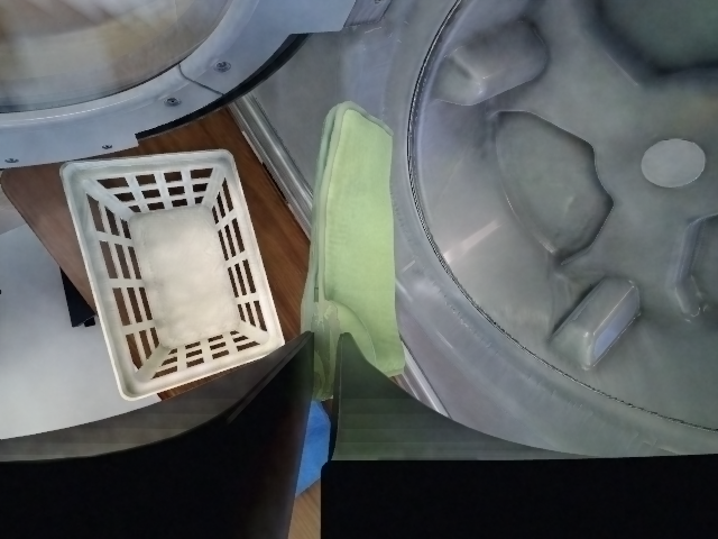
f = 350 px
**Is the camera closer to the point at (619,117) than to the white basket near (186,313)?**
Yep.

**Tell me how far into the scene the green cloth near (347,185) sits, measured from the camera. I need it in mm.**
As far as I can tell, the green cloth near (347,185) is 126 millimeters from the camera.

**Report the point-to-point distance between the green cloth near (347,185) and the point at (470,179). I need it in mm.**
Measured in 3D, the distance from the green cloth near (347,185) to the point at (470,179) is 172 millimeters.

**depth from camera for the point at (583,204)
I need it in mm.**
The point at (583,204) is at a depth of 250 millimeters.

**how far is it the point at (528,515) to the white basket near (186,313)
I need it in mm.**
Measured in 3D, the distance from the point at (528,515) to the white basket near (186,313) is 297 millimeters.

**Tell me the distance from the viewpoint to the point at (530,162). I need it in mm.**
Seen from the camera, the point at (530,162) lies at a depth of 265 millimeters.

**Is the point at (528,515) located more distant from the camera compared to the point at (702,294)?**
Nope.

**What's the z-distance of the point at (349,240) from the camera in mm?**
The camera's distance to the point at (349,240) comes out to 127 millimeters.

